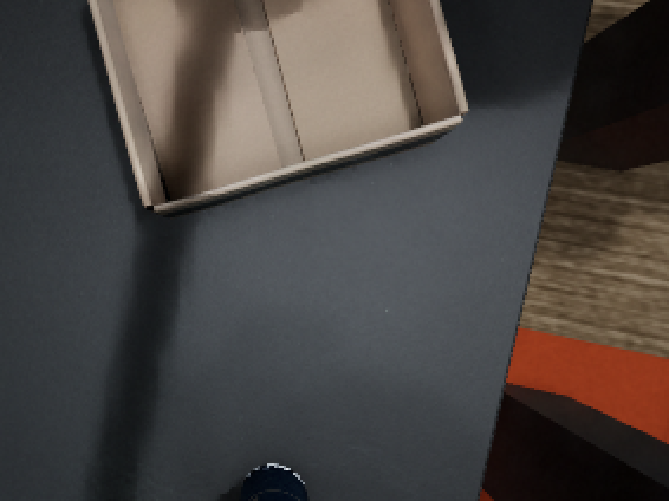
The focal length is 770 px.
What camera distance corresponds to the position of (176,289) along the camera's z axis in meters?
0.617

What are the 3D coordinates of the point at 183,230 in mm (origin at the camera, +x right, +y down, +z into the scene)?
(-124, -17, 618)

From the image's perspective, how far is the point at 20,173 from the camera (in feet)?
1.982

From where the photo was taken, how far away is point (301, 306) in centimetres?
62.7

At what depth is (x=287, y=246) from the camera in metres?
0.626

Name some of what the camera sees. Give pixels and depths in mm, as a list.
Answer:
- blue can (282, 495): 546 mm

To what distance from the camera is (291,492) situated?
56.1cm

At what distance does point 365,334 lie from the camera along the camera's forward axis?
2.074ft

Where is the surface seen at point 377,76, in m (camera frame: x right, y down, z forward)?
(0.026, -0.133, 0.623)

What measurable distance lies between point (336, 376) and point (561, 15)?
0.318 metres

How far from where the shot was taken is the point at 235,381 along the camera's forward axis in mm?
622

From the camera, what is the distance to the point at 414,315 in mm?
636

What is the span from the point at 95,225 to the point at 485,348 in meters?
0.318
